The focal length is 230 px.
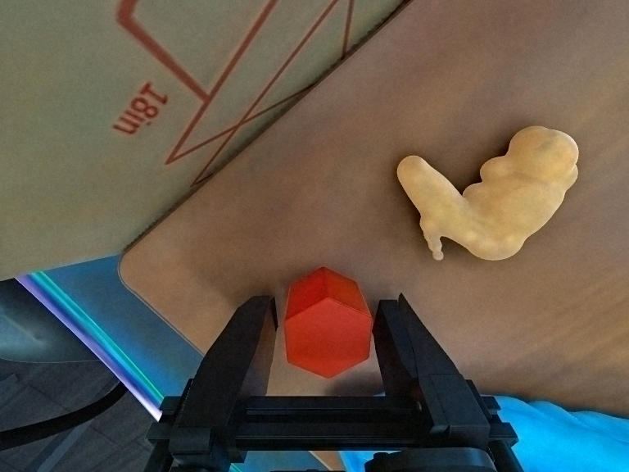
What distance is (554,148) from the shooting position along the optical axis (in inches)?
2.86

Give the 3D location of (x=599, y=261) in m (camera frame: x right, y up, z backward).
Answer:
(0.132, -0.012, -0.105)

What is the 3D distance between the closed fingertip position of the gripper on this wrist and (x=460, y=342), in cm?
7.4

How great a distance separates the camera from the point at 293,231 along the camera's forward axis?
98 mm

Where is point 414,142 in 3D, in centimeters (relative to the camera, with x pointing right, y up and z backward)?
(3.9, 3.7, -9.0)

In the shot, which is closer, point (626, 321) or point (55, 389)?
point (626, 321)

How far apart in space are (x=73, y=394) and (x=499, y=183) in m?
1.603

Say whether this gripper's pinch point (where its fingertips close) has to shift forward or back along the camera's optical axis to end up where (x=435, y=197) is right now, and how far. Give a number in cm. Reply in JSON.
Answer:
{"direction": "back", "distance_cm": 2.3}

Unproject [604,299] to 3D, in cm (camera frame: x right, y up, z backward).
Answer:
(14.1, -3.1, -11.1)

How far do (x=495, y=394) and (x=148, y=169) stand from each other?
0.630 feet

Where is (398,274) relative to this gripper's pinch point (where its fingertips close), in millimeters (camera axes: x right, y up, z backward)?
(34, 15, -1)

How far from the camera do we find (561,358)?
0.120 meters

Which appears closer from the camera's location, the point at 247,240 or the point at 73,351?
the point at 247,240

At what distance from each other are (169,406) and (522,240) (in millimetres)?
129

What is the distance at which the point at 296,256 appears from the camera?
0.333 feet

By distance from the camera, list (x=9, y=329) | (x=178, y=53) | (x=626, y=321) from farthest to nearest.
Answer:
(x=9, y=329) → (x=626, y=321) → (x=178, y=53)

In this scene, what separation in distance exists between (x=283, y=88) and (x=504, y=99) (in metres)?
0.083

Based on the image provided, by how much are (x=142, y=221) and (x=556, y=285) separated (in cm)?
18.7

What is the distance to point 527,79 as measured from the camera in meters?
0.085

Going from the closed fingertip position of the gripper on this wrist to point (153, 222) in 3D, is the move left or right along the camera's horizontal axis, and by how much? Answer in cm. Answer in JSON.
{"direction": "left", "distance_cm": 7.5}

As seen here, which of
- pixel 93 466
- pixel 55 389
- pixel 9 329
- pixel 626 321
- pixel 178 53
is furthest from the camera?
pixel 93 466

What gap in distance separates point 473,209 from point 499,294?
0.054 meters

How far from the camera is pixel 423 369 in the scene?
6.6 cm

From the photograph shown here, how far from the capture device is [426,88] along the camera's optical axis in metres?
0.085

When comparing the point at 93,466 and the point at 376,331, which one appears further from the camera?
the point at 93,466

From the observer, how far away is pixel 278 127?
0.286 ft

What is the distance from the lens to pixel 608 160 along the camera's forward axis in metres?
0.093
